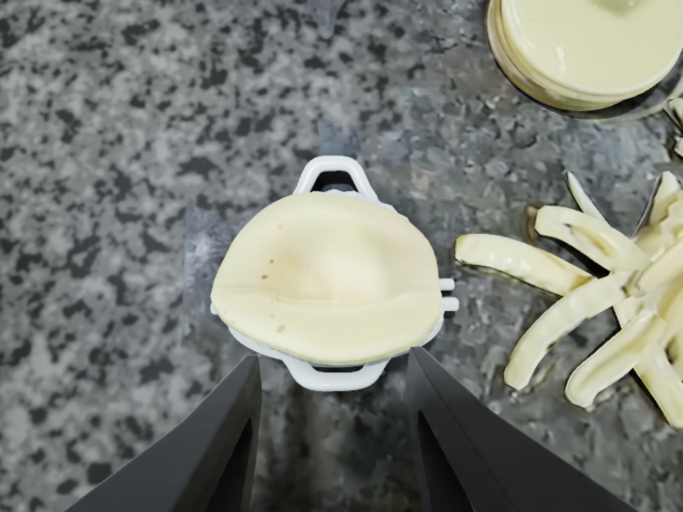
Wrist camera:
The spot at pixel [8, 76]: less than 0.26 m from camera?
yes
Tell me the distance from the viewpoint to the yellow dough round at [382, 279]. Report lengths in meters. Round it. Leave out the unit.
0.17
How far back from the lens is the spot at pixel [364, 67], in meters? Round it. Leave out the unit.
0.19
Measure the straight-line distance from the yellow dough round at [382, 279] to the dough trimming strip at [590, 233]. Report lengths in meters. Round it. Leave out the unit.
0.08
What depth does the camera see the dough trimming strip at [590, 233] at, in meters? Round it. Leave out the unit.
0.17
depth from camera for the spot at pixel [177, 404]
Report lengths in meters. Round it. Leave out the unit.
0.16
